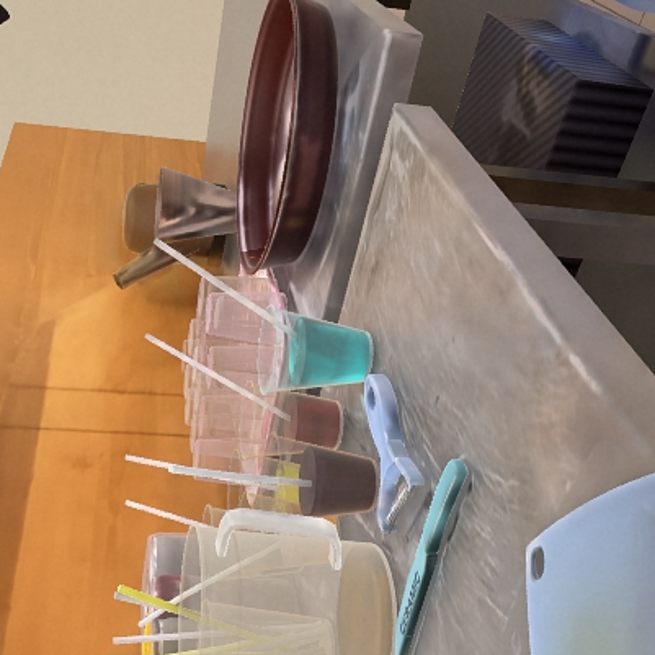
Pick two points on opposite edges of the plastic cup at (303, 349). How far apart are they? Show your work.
True span ≈ 10.1 cm
Edges: (258, 349), (372, 349)
Span in pixels = 372 - 258 = 114 px
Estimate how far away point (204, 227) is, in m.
1.313
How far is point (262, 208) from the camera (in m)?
1.151
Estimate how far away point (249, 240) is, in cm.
112.4
